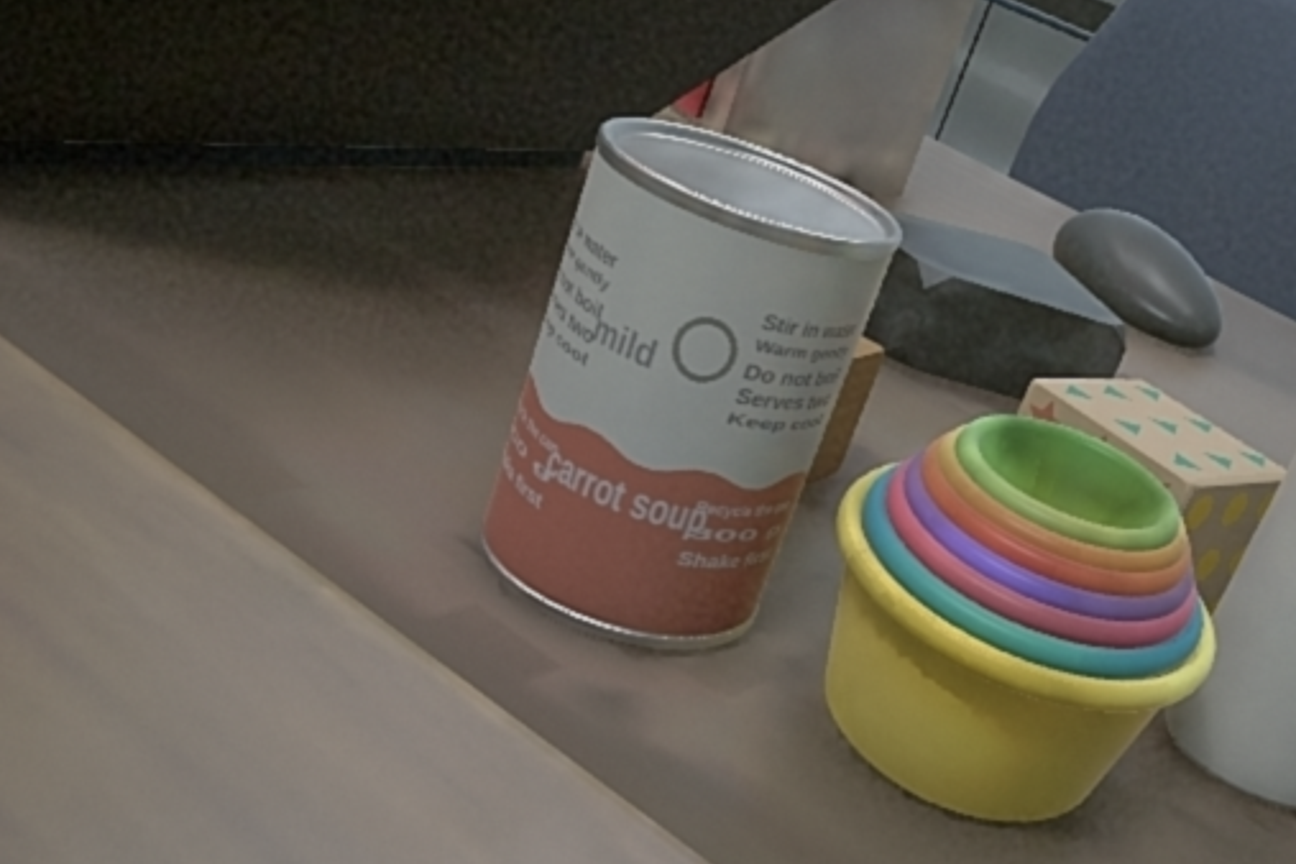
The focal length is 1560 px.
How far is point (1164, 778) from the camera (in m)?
0.361
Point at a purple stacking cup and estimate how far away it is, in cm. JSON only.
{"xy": [1138, 609], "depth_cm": 30.3}
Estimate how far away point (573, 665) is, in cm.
31.6
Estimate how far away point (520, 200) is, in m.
0.579
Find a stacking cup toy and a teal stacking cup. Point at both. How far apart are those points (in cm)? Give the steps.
Stacking cup toy: pixel (1008, 760), depth: about 30.6 cm
Teal stacking cup: pixel (1000, 637), depth: about 29.2 cm
Gap in the image plane: about 2.6 cm
Depth gap = 30.6 - 29.2 = 1.4 cm
Total distance = sqrt(gap in the image plane^2 + depth gap^2) = sqrt(2.6^2 + 1.4^2) = 3.0 cm
